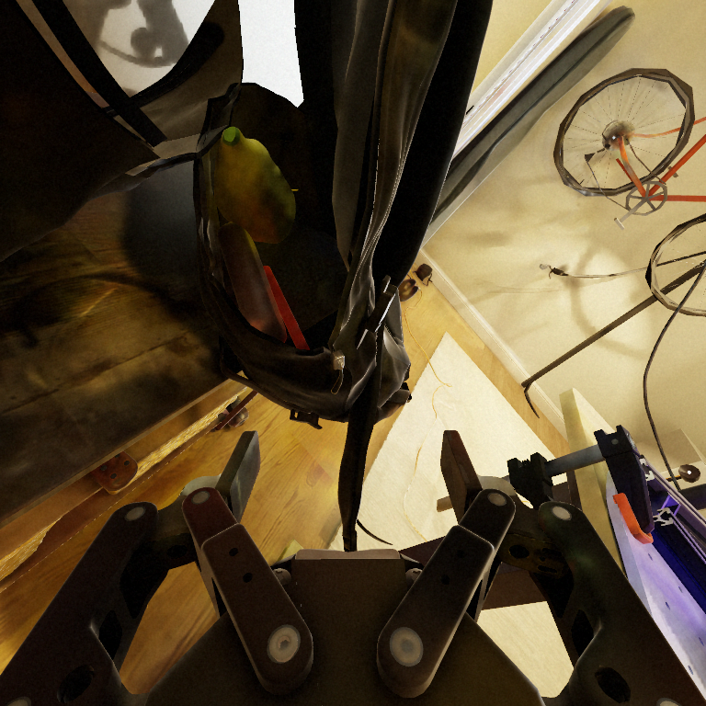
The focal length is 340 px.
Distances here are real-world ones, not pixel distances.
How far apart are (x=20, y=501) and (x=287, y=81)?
2.307 feet

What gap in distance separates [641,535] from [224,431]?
103.7 centimetres

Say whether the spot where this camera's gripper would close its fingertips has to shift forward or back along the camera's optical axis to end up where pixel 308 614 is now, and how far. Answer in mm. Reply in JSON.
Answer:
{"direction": "back", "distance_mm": 89}

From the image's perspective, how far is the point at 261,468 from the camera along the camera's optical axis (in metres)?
1.098

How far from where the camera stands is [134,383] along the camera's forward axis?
0.240m

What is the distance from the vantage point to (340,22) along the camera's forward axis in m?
0.291

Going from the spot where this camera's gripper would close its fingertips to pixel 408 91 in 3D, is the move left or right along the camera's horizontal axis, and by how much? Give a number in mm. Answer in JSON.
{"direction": "right", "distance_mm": 24}

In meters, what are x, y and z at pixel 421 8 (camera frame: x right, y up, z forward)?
(0.024, 0.118, 0.116)

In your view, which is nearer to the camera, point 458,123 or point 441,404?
point 458,123

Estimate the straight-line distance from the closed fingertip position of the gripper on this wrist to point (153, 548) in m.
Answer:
0.092

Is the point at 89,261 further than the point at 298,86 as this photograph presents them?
No

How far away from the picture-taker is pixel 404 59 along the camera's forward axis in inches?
4.84

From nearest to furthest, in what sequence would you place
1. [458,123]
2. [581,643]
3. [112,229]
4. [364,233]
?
[581,643]
[364,233]
[458,123]
[112,229]

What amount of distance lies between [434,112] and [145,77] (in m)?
0.441

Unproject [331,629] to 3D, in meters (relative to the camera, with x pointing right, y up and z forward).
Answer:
(-0.005, -0.065, 0.079)

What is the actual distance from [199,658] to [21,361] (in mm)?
220

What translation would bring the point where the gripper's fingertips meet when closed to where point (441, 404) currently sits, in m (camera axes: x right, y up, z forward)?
(0.541, -0.270, 1.888)

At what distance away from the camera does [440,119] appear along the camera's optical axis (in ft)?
0.631

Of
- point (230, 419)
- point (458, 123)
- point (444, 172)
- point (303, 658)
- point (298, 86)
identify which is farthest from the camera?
point (230, 419)

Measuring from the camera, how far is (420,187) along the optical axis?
0.741 ft

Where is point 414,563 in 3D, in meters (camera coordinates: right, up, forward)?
(0.017, -0.059, 0.096)

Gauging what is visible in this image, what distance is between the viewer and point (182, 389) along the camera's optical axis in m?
0.260

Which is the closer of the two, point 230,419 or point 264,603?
point 264,603

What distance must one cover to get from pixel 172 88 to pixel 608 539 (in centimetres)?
59.5

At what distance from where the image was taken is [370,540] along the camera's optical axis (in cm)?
120.5

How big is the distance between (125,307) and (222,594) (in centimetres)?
25.3

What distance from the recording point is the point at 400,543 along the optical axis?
4.206 feet
